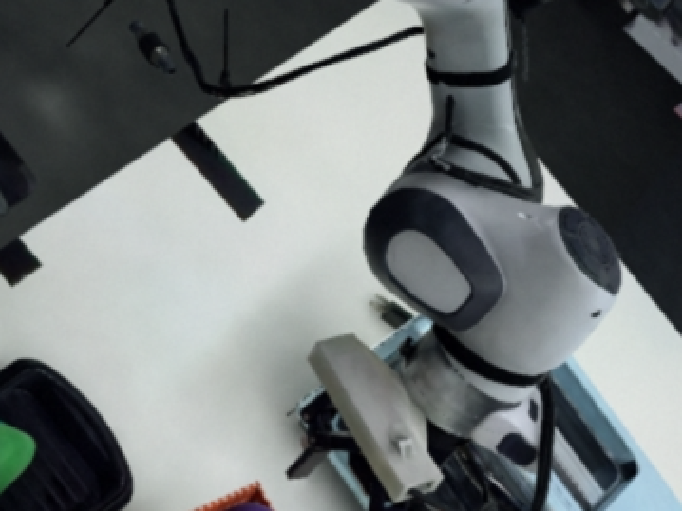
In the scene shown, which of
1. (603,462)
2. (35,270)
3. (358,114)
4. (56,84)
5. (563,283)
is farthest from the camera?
(56,84)

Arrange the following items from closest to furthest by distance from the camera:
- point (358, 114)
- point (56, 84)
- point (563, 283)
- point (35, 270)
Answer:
point (563, 283) < point (35, 270) < point (358, 114) < point (56, 84)

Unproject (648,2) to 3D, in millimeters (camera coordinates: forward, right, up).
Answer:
(2039, 290, 238)

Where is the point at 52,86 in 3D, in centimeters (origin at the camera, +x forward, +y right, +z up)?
(334.6, -44.4, 26.0)

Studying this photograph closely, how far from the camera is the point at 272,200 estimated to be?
2.251 m

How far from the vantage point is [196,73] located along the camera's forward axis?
1.628 metres

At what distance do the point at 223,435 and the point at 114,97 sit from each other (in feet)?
4.937

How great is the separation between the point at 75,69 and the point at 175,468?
5.121 feet

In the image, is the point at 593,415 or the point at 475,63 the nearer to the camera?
the point at 475,63

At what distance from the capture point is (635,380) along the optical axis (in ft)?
8.334

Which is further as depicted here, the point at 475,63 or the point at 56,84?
the point at 56,84

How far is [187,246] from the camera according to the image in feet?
6.954

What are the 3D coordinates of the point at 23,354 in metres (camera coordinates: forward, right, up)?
(1.893, -0.276, -0.086)

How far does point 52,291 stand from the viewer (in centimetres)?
195.9

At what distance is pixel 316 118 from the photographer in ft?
7.817

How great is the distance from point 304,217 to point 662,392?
0.551m

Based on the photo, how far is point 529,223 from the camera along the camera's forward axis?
1.517 meters

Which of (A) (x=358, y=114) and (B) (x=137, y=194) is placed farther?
(A) (x=358, y=114)

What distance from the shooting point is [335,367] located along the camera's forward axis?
1.564 metres

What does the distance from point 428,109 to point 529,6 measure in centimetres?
45.7

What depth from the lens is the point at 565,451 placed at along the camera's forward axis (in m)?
2.028

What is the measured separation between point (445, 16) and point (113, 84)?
6.386 ft
